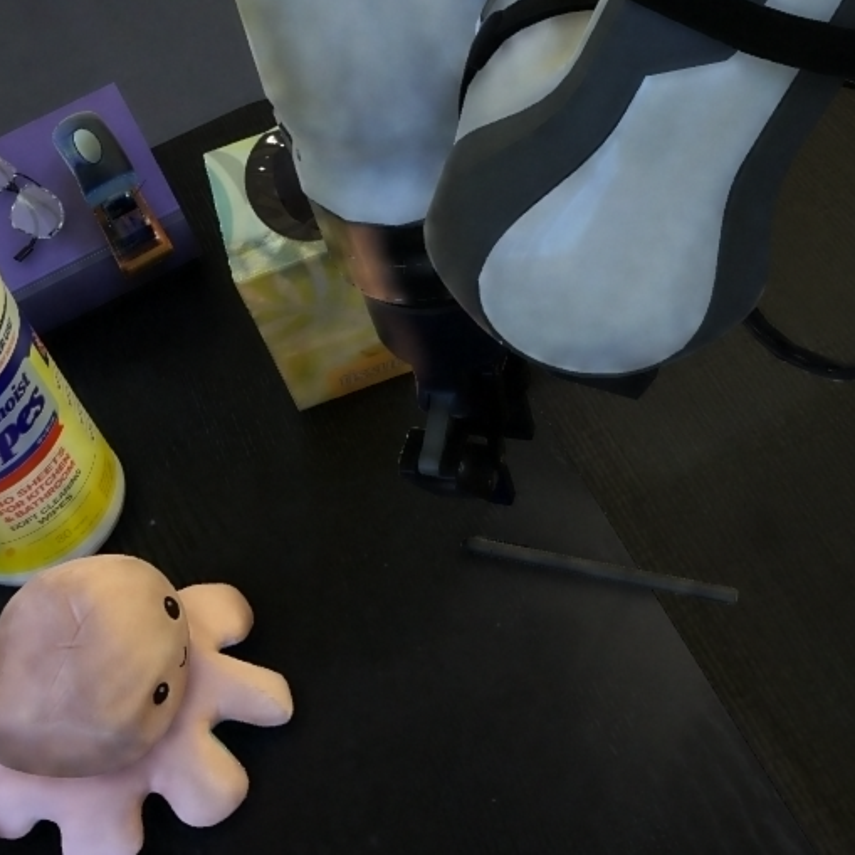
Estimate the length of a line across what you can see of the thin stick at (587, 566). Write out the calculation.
Physical size ≈ 15.2 cm
Edges: (461, 541), (737, 596)
Apparent size = √((737 - 461)² + (596 - 541)²) = 281 px
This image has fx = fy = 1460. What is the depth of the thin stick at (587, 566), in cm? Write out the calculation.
Distance = focal length × physical size / apparent size = 1460 × 15.2 / 281 = 79.0 cm
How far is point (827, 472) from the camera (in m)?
1.616
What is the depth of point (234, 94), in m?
1.548
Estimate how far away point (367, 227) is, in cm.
53.2
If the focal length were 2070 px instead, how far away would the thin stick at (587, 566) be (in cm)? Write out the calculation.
Distance = focal length × physical size / apparent size = 2070 × 15.2 / 281 = 112.0 cm
